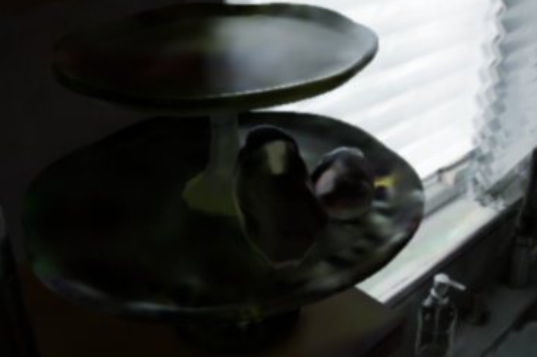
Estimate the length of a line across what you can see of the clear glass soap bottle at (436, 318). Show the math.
Physical span ≈ 6.8 cm
Endpoints: (418, 315), (455, 323)
Span in pixels = sqrt((455 - 418)^2 + (323 - 315)^2) = 38 px
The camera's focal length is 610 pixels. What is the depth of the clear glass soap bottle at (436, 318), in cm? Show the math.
Distance = focal length * physical span / span in pixels = 610 * 6.8 / 38 = 109.2 cm
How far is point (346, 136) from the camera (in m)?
0.582
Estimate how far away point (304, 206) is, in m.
0.384
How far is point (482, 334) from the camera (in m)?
1.245
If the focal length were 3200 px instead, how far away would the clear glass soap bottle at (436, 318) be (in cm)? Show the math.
Distance = focal length * physical span / span in pixels = 3200 * 6.8 / 38 = 572.6 cm
